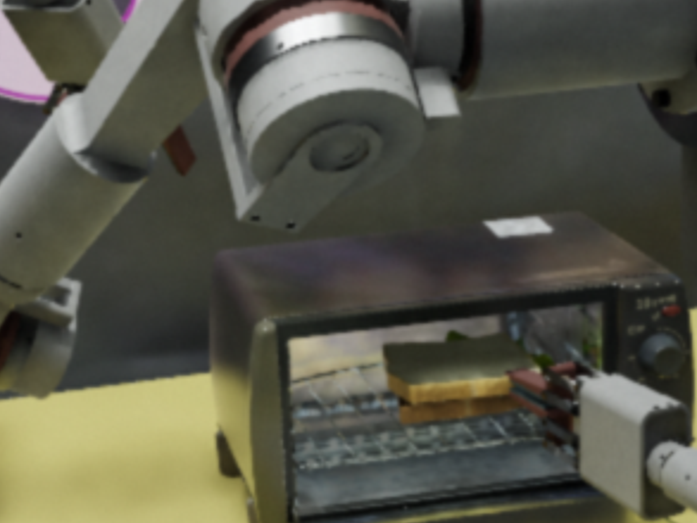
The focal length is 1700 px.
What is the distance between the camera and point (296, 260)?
150.6 cm

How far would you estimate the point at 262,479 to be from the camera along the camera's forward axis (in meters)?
1.371

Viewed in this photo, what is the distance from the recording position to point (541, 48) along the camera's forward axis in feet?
2.718

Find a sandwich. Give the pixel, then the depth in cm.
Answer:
[469,379], 141.6 cm

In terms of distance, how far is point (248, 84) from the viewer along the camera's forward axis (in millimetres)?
790

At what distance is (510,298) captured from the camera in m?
1.390

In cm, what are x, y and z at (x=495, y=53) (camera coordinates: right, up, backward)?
(7.0, 9.9, -82.3)

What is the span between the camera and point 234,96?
0.799 meters

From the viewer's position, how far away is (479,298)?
1386mm

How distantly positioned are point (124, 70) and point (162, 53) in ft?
0.104

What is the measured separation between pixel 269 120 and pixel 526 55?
138mm

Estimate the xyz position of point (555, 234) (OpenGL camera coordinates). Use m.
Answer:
(0.185, 0.024, -1.549)

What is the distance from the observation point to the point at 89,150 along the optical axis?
0.964m

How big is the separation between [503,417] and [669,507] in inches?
11.17
